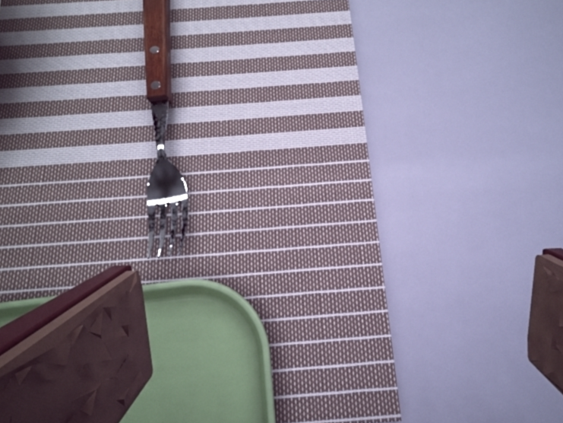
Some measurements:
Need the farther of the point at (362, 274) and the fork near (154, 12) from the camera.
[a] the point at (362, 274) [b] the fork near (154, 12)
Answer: b
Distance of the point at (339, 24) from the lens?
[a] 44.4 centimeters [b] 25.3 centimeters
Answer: b
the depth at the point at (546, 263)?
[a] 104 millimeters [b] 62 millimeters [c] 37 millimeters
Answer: b
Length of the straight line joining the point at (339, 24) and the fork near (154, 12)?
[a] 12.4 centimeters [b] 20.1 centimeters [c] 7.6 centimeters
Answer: a
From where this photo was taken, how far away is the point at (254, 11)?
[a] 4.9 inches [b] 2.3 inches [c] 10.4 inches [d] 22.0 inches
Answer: c
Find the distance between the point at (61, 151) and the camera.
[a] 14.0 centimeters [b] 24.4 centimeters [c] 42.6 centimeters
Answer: b
